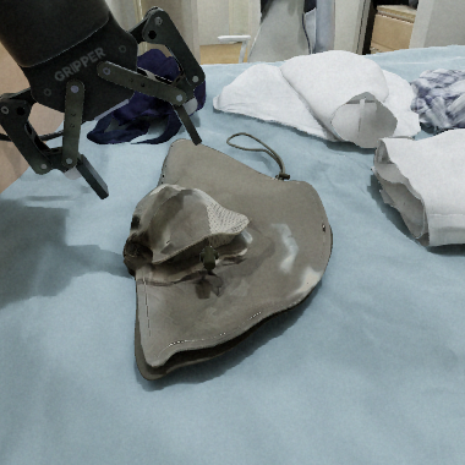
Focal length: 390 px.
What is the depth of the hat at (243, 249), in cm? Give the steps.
True size ≈ 19.5 cm
Endpoints: (124, 264), (332, 239)
Size in the image = √((332 − 124)² + (264 − 239)²) = 209 px
Distance from the camera = focal length × true size ÷ size in the image = 390 × 19.5 ÷ 209 = 36.4 cm
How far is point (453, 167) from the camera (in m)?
0.454
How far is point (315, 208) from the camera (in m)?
0.413
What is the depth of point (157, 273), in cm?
32.7
